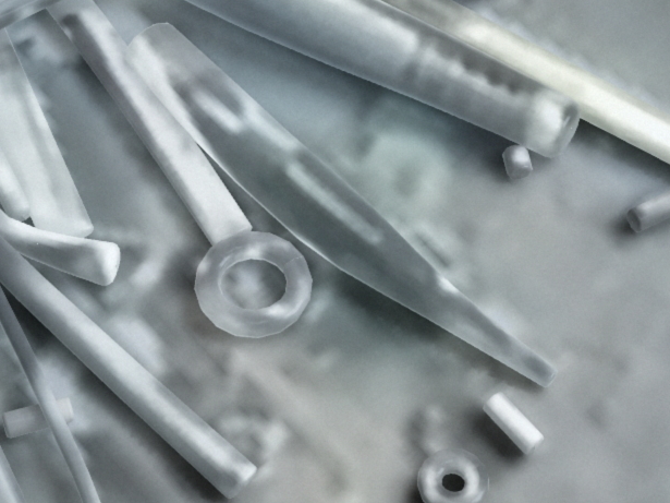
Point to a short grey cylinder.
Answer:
[12, 419]

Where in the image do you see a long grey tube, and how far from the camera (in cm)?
[496,106], 51.6 cm

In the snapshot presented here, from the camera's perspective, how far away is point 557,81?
52.5cm

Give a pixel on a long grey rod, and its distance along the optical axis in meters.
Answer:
(161, 411), 0.484 meters

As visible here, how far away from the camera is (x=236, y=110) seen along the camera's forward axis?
1.681 feet

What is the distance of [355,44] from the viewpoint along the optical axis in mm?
520

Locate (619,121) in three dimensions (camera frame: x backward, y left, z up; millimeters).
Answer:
(-522, -63, 29)

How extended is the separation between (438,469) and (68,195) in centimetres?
10.1

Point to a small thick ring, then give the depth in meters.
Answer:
(434, 492), 0.479 meters

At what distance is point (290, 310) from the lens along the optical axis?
1.625ft

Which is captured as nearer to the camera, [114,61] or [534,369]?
[534,369]

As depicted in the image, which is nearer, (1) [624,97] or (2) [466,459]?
(2) [466,459]

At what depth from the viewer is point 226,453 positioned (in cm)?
48.0

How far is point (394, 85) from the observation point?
0.52 meters

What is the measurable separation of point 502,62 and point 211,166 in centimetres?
6.9

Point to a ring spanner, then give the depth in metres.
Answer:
(181, 168), 0.512 metres

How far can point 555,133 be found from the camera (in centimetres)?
51.3

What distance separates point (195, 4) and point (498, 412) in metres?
0.12

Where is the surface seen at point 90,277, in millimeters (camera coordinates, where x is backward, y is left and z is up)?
(-499, 52, -6)

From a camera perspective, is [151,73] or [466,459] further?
[151,73]

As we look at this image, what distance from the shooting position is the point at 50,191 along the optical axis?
20.03 inches
